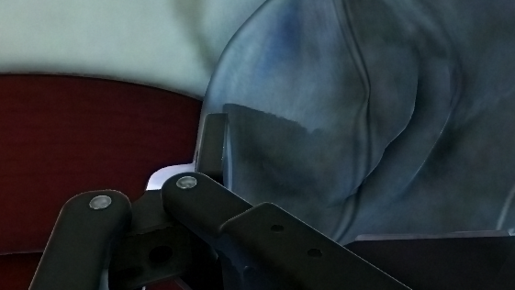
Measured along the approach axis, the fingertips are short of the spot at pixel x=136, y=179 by 0.5 centimetres.
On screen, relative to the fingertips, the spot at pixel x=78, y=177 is lower.
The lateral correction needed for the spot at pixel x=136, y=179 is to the left.
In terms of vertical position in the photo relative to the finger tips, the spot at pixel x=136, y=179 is further down.
